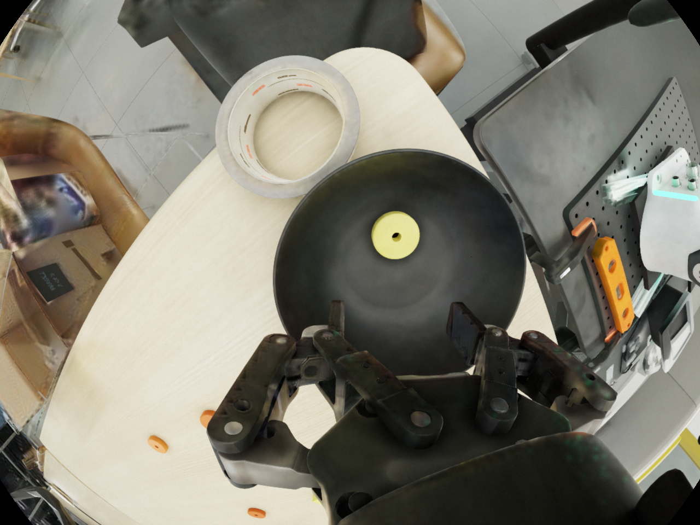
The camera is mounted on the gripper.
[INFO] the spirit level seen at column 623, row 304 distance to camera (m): 0.29
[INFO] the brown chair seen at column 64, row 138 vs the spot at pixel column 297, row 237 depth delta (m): 0.19
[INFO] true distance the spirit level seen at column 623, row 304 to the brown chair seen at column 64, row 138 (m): 1.14
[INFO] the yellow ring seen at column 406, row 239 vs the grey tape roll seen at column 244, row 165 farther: yellow ring
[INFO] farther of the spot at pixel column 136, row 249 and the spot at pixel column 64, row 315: spot at pixel column 64, row 315
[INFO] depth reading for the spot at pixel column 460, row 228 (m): 0.22
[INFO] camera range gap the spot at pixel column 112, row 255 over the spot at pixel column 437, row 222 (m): 0.25
